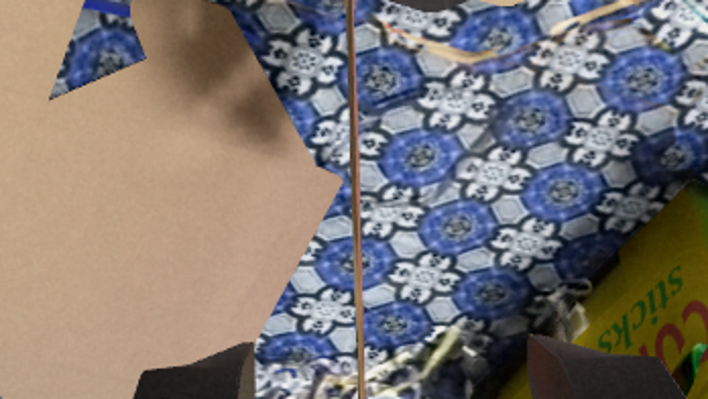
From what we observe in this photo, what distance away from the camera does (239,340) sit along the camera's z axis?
824mm

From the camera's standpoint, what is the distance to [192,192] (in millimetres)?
748

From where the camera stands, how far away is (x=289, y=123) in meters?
0.72

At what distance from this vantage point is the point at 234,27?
2.238 ft

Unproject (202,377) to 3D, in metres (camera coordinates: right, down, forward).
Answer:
(-0.019, 0.022, 0.196)

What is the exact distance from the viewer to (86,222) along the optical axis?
75.6cm

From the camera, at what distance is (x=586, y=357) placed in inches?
7.98

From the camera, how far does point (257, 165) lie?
29.11 inches

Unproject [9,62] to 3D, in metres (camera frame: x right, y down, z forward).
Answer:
(-0.148, -0.059, 0.685)

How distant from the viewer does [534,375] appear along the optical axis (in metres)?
0.23

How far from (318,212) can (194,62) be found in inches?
4.31

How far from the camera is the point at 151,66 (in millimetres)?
693

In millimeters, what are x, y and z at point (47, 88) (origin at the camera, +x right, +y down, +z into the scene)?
(-133, -48, 697)
